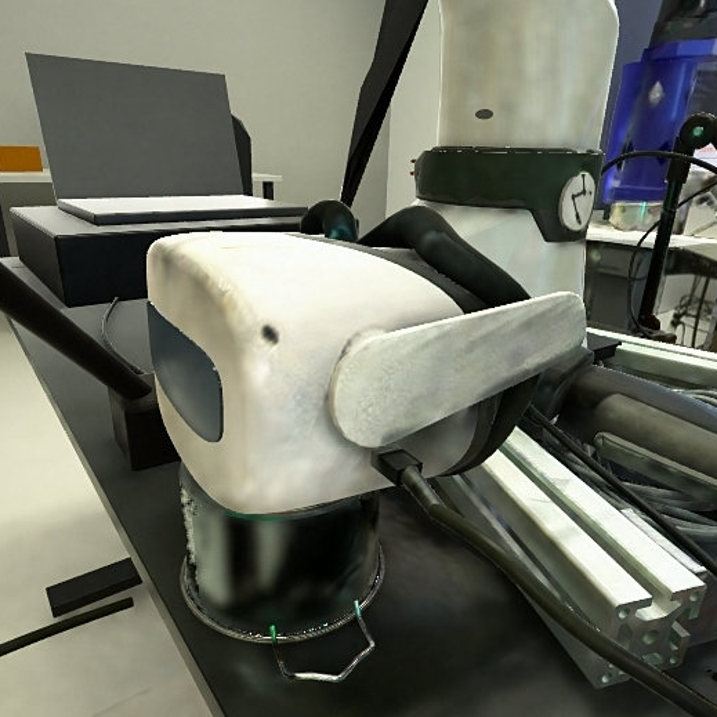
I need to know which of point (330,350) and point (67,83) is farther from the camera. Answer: Point (67,83).
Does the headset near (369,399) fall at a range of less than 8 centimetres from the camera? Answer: No.
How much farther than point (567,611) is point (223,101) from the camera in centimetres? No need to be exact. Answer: 94 centimetres.
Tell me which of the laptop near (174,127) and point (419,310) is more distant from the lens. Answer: The laptop near (174,127).
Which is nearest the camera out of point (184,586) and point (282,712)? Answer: Point (282,712).
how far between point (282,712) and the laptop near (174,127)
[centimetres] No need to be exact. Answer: 102 centimetres.
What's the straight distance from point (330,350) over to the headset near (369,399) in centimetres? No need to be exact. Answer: 2 centimetres.
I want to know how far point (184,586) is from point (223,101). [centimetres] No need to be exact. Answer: 102 centimetres.
